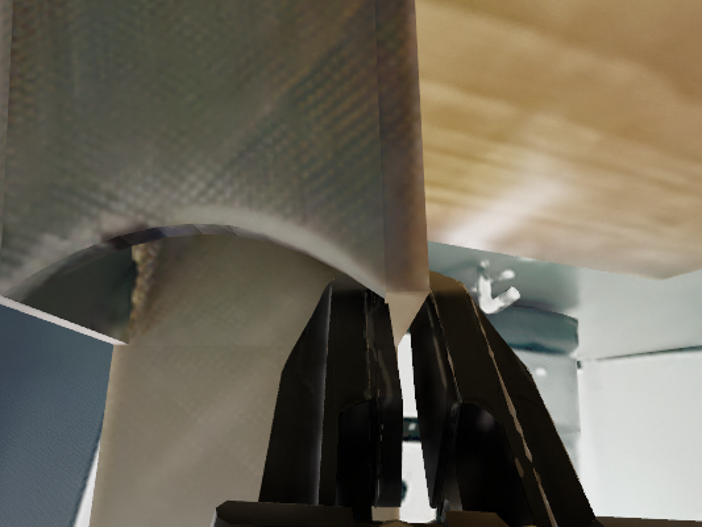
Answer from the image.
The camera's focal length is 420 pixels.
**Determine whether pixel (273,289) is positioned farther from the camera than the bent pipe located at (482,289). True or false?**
false

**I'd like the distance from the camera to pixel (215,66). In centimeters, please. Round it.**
8 cm.

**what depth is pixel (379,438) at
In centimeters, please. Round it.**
About 6 cm.

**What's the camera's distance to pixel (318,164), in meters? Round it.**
I'd say 0.07 m.

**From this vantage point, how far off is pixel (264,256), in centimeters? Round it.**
It's about 12 cm away.

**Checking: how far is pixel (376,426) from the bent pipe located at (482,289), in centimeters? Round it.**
Roughly 158 cm.

